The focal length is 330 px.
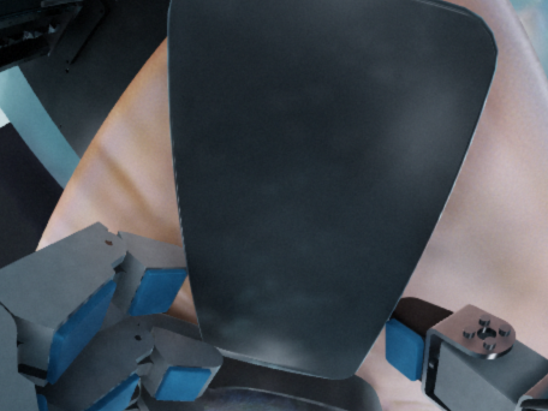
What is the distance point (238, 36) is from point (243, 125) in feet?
0.069

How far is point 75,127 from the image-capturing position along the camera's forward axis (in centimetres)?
65.5

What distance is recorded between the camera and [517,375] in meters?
0.063

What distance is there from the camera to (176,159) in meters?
0.087

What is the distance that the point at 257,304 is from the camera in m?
0.117

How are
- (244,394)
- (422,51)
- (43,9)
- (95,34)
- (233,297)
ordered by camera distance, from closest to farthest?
(422,51) → (233,297) → (244,394) → (43,9) → (95,34)

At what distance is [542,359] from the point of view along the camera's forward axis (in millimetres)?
64

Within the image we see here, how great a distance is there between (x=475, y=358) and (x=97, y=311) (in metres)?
0.109

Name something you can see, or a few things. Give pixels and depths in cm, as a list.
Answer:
- black phone [351,150]: 7.3 cm

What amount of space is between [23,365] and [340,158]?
0.100 metres

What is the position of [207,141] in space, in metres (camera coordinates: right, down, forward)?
(-0.017, -0.016, 0.081)

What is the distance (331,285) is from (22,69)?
896 millimetres

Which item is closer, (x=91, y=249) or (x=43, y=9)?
(x=91, y=249)

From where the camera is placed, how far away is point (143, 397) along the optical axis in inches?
4.75

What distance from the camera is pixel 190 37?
2.59 inches

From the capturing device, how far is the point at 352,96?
2.58 inches

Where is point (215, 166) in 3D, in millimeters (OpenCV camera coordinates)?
(-15, -10, 85)

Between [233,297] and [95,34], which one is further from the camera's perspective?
[95,34]
